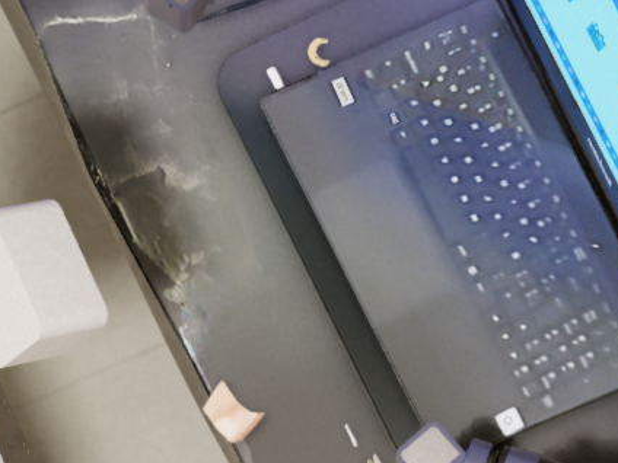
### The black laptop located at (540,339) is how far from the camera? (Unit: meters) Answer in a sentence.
I'd estimate 4.25 m.

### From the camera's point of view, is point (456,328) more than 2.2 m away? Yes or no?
yes

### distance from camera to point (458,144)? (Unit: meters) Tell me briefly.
Looks like 4.30 m.

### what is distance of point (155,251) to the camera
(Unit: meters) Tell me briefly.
Approximately 4.31 m.

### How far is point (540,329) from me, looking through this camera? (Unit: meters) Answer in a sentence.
The depth is 4.26 m.

